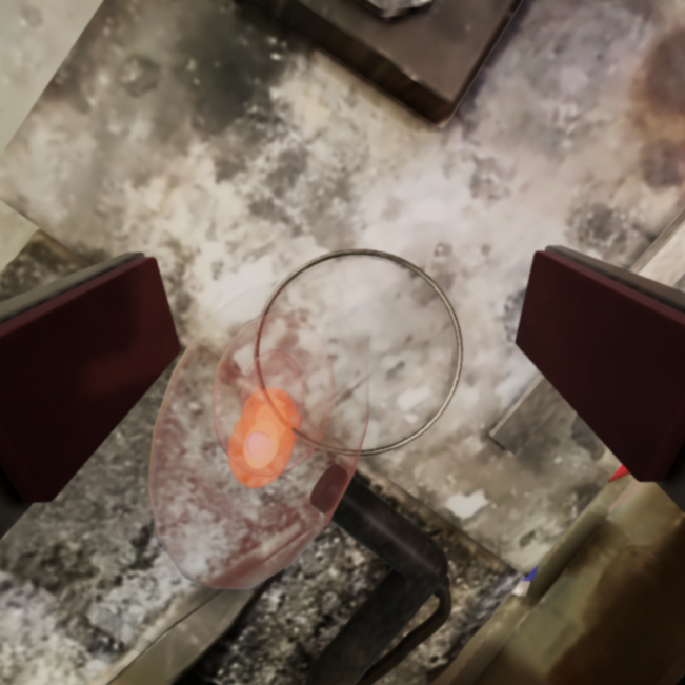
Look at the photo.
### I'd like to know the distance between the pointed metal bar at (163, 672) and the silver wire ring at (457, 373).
0.132 m

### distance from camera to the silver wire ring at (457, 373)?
0.103 m

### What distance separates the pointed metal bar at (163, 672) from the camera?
0.118 m

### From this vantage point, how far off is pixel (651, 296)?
0.047 m

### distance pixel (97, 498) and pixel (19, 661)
0.061 m

